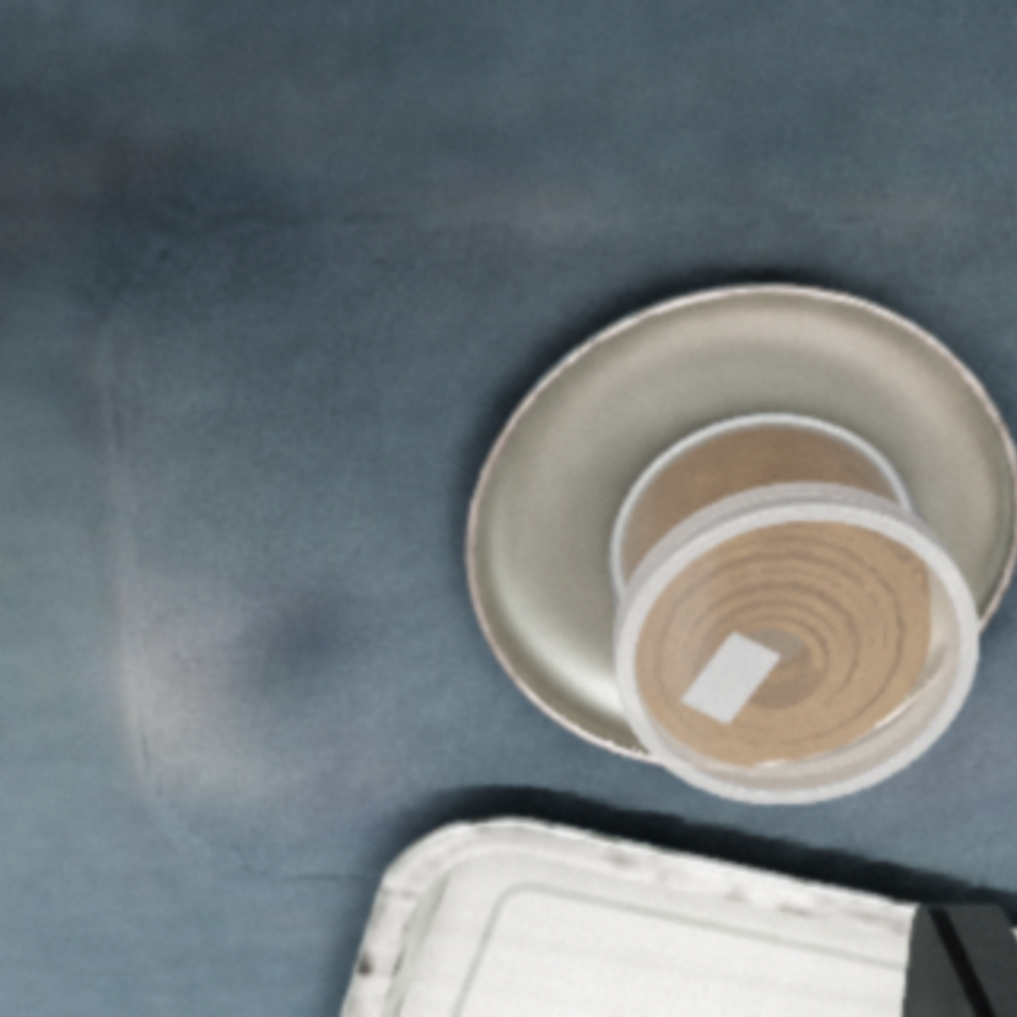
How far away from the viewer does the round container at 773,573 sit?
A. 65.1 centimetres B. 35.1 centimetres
B.
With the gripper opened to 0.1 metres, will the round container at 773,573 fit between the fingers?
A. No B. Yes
B.
